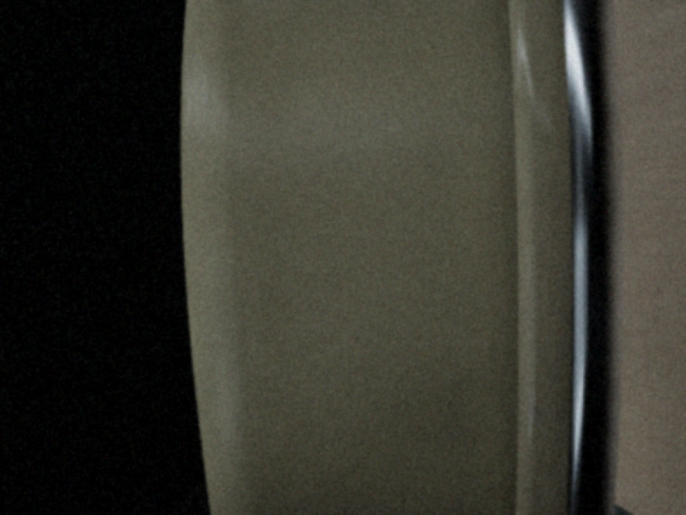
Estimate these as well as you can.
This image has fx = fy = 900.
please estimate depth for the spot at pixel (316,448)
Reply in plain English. Measured from the camera, the spot at pixel (316,448) is 6.4 cm away.
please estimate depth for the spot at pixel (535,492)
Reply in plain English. Measured from the camera, the spot at pixel (535,492) is 5.6 cm away.
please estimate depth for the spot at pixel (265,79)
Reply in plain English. Measured from the camera, the spot at pixel (265,79) is 6.2 cm away.
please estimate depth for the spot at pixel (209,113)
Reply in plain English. Measured from the camera, the spot at pixel (209,113) is 6.3 cm away.
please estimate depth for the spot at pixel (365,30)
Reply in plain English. Measured from the camera, the spot at pixel (365,30) is 6.0 cm away.
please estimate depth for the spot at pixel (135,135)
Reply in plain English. Measured from the camera, the spot at pixel (135,135) is 143.0 cm away.
